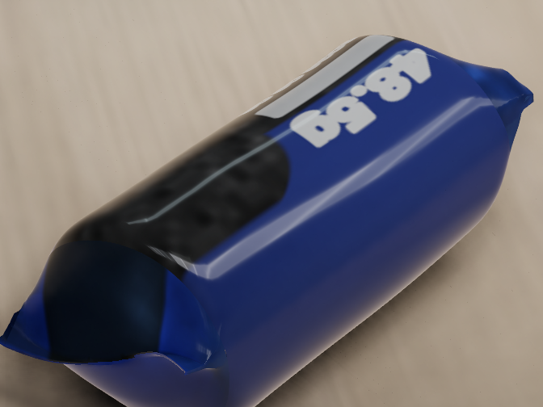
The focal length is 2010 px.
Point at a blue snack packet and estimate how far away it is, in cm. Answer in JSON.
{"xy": [231, 260], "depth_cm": 35.4}
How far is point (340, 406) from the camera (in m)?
0.39
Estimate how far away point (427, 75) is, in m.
0.39
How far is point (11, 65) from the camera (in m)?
0.44
